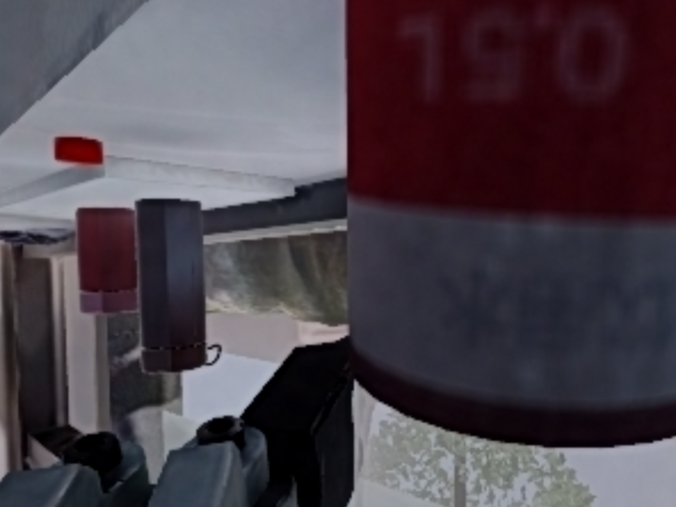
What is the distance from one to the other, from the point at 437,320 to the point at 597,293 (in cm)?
1.9

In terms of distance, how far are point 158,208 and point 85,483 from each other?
0.65 metres

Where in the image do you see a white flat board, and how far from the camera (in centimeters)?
(222,186), 59.8 centimeters

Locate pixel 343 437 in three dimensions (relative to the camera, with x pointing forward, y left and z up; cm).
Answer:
(8.7, -0.3, -3.0)

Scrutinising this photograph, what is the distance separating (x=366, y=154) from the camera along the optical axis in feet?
0.23

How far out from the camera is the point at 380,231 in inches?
2.64

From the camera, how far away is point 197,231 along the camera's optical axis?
2.305 feet

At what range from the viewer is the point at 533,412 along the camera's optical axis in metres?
0.06

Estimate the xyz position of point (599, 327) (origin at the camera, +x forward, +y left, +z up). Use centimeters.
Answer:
(5.2, -2.9, -0.8)

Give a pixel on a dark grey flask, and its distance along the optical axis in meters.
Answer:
[181,291], 0.683 meters

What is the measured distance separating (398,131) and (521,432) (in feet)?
0.12

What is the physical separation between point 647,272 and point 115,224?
774 mm

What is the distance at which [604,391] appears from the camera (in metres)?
0.05

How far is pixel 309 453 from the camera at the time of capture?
7.4 centimetres

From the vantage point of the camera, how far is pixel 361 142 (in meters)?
0.07

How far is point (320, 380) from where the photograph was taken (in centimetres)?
8.7
